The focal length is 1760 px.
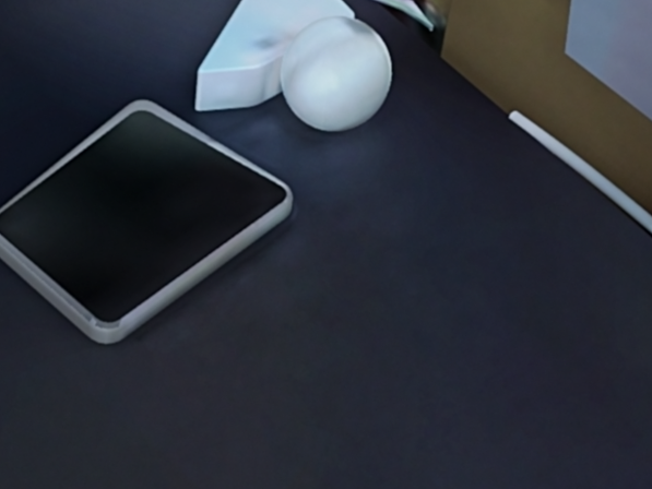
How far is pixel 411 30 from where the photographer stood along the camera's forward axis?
1.08 meters

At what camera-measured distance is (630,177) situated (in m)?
0.94

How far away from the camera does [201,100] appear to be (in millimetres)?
952

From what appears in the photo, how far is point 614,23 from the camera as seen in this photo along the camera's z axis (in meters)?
0.91

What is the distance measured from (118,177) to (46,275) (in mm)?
83

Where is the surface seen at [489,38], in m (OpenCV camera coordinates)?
(0.091, -0.115, 1.001)

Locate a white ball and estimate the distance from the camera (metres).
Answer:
[354,83], 0.915 metres

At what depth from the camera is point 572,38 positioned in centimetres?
94.2

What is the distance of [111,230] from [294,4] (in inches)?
8.38

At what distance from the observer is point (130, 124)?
920 mm

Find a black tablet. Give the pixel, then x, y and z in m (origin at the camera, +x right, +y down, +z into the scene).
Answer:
(95, 202), at (-0.114, -0.021, 0.868)

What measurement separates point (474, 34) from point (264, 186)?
187 millimetres

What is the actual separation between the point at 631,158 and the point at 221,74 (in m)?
0.22

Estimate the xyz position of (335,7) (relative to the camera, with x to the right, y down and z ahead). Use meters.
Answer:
(0.005, -0.134, 1.002)

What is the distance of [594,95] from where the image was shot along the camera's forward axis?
94.2 centimetres

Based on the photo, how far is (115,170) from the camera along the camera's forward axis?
34.99 inches
